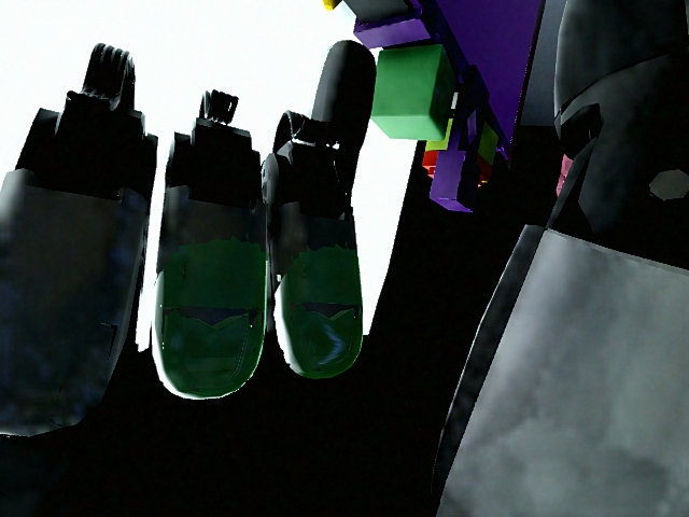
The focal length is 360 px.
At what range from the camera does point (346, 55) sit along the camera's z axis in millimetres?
107

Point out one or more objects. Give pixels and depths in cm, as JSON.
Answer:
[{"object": "purple panel", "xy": [487, 40], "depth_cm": 19.3}, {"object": "green cube block", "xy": [406, 97], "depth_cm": 15.1}]

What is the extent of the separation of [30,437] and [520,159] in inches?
37.14

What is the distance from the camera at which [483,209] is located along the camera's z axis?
2.787 feet

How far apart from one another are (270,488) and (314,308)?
3.6 centimetres

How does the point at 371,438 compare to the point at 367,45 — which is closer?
the point at 371,438

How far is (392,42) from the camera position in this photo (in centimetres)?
14.8

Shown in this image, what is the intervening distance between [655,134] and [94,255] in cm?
6.8

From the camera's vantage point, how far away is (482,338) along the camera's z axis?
45 mm

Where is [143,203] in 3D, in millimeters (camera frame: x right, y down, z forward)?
(-30, -8, 55)

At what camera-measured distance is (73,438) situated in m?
0.063

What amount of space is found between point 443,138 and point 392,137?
2.5 cm

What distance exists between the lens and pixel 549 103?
0.550 meters

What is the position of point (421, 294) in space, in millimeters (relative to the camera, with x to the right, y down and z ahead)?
(155, 73, 727)

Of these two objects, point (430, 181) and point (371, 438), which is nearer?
point (371, 438)

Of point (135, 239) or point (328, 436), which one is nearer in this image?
point (135, 239)

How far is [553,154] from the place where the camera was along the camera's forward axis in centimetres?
83.4

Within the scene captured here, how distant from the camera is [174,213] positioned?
0.184 ft
